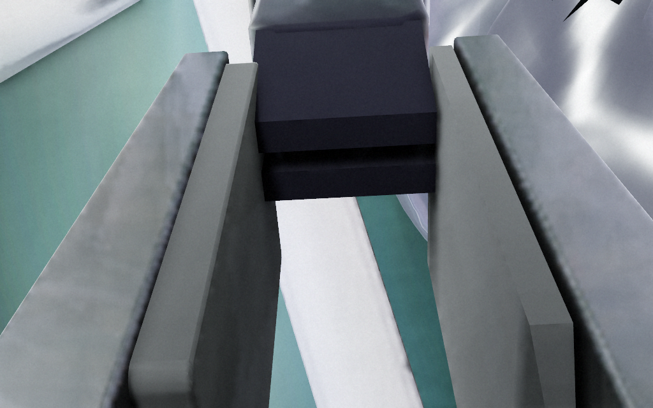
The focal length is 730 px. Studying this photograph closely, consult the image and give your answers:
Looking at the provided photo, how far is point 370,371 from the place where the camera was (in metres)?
0.29

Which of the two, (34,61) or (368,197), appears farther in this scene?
(34,61)

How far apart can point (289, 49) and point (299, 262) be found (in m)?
0.24

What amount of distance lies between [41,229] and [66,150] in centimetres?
3.9

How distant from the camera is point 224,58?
0.221ft

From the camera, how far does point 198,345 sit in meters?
0.04

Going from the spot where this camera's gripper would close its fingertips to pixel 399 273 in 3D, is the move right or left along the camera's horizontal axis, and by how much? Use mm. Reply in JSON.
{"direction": "right", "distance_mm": 27}

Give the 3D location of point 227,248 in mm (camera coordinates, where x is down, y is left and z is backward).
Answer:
(3, 6, -45)

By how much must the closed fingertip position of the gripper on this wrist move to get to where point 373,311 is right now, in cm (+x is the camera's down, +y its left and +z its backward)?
(4.7, -1.7, -22.1)

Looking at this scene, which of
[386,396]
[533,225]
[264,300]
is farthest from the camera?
[386,396]

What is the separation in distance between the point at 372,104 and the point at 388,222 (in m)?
0.24

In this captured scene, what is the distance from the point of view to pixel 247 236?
54 millimetres

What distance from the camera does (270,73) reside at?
0.07 meters

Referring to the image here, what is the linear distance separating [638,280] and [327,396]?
0.27 m

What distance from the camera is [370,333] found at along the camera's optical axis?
0.967 ft

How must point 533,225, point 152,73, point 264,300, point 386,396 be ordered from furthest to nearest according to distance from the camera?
1. point 152,73
2. point 386,396
3. point 264,300
4. point 533,225

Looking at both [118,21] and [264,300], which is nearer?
[264,300]

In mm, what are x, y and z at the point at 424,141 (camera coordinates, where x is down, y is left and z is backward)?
(-5, -8, -63)

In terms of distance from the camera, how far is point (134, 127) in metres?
0.33

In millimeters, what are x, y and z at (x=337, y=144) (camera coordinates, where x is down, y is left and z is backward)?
(-5, -1, -63)

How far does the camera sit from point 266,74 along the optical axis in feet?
0.22

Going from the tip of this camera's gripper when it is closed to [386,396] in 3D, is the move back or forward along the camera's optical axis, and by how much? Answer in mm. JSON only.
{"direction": "forward", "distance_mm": 218}

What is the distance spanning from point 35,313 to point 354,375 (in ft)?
0.88

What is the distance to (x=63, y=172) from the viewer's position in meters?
0.34

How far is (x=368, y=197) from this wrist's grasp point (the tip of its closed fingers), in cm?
22.6

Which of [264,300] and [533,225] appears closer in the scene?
[533,225]
